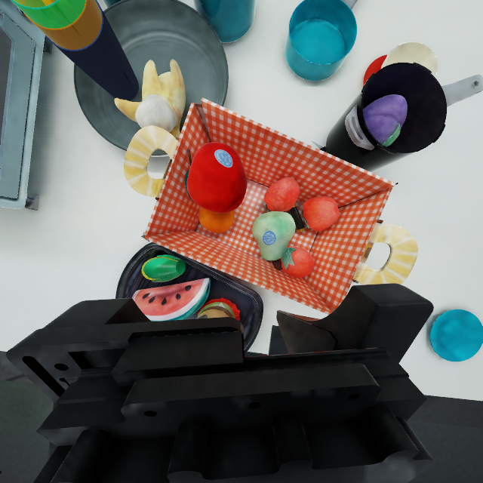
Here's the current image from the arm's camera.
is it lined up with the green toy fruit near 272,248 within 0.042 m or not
no

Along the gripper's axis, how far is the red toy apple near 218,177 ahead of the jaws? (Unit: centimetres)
5.5 cm forward.

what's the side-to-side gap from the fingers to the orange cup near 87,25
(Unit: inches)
Just about 6.9 in to the left.

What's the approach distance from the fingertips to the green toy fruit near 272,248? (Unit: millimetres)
Around 88 mm forward.

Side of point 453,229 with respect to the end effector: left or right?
right

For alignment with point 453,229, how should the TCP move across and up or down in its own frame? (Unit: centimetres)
In gripper coordinates, pointing the fingers straight at point 453,229 calls for a shift of 40.6 cm to the right and 5.2 cm up.

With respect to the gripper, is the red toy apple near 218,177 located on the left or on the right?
That's left.

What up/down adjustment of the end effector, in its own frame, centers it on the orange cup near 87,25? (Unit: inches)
In gripper coordinates, the vertical correction needed to align with the orange cup near 87,25 is 11.9 in up.

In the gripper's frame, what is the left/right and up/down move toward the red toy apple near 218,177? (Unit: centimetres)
It's 2.3 cm to the left and 13.7 cm up.

